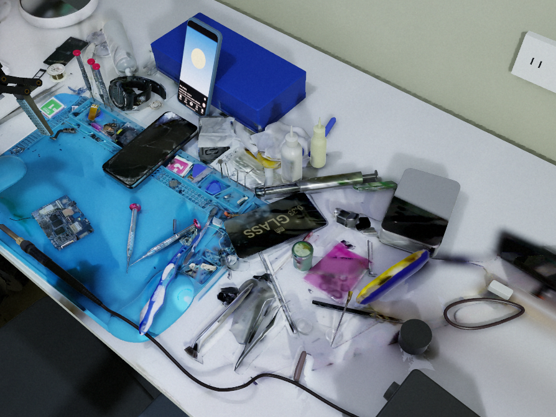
The depth at the black soldering iron @ (60, 271) is 0.85m.
Measured from the camera, the black cracked phone @ (130, 172) is 0.95m away.
Of the surface at (145, 329) and the black glass card @ (301, 218), nearest the camera position is the surface at (145, 329).
